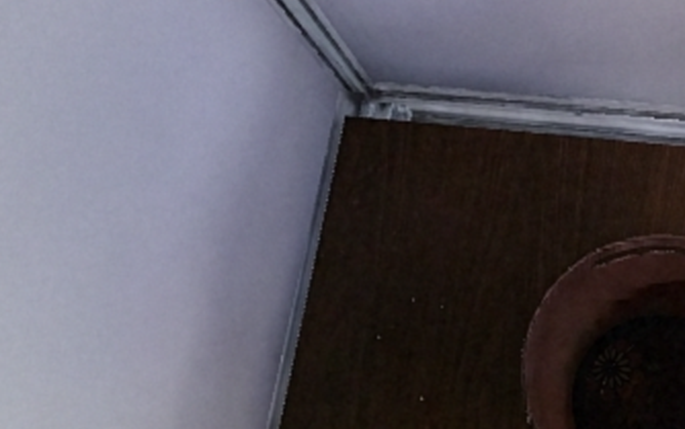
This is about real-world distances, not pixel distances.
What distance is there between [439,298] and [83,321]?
47.2 centimetres

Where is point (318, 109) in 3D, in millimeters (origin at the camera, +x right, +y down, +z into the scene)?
(-30, -131, 1179)

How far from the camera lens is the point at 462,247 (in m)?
1.120

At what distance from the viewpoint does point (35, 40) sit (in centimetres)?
66.6

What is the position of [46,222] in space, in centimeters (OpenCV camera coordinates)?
(-22.1, 0.6, 70.6)

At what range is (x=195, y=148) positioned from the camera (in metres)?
0.902

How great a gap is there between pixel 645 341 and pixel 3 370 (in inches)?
25.66

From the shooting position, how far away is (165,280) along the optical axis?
881 mm

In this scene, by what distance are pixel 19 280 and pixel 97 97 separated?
0.156 m

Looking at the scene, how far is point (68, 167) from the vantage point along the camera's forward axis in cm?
72.2

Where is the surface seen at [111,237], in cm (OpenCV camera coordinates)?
(-19.2, 1.9, 79.0)

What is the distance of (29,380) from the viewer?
0.714 metres

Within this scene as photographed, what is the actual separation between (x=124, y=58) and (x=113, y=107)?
42 millimetres

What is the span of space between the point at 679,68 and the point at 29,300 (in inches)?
28.48

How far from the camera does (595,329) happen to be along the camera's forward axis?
3.287ft

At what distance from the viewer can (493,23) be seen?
3.353 feet

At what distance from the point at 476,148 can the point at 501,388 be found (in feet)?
0.929

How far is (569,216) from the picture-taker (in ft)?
3.580
